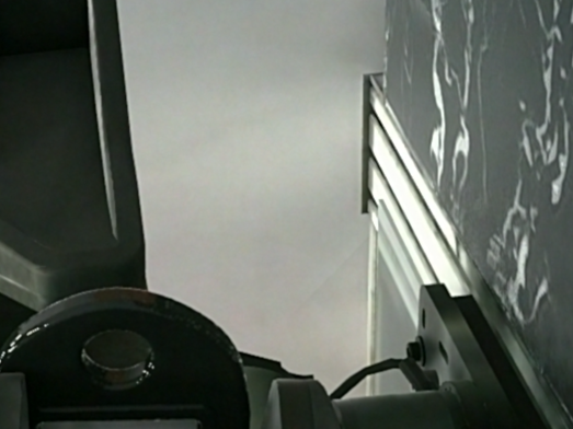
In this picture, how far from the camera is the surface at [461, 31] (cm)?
approximately 56.9 centimetres
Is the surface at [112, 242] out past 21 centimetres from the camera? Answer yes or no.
no
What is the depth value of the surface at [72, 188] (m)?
approximately 0.162 metres
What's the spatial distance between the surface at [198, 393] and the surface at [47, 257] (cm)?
approximately 4.6 centimetres
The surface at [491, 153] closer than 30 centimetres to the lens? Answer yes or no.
no
